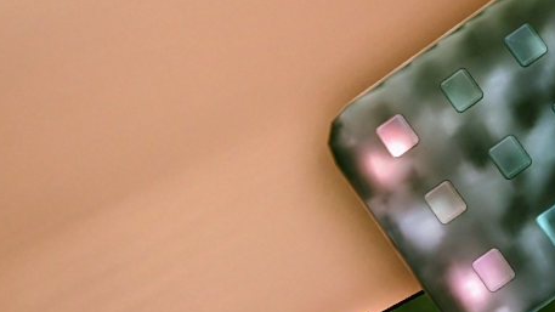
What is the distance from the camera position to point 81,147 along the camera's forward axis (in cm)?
32.5

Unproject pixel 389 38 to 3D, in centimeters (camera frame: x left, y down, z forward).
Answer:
(-1.9, -2.0, 32.0)

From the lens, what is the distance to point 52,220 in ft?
1.065

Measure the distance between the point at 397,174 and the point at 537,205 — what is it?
0.89 inches

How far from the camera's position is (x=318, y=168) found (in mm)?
320

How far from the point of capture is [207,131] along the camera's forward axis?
1.059 ft

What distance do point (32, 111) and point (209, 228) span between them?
0.123ft

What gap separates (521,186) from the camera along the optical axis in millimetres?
297

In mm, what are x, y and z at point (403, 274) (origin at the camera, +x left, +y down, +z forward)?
(-21, 20, 318)

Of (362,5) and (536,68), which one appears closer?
(536,68)

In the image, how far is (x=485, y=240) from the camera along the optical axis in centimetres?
29.7

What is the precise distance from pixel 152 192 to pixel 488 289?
6.3cm

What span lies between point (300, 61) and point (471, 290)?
52 millimetres

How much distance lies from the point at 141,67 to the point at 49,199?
2.8 centimetres

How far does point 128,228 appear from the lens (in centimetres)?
32.3

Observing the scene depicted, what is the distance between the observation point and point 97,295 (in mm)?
323

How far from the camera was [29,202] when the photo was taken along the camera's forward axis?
0.325m

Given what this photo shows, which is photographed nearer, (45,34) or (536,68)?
(536,68)

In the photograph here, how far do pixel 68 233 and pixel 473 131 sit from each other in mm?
74

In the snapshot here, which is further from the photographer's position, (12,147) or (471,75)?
(12,147)

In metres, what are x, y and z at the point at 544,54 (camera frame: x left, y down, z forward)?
(-0.042, -0.016, 0.297)
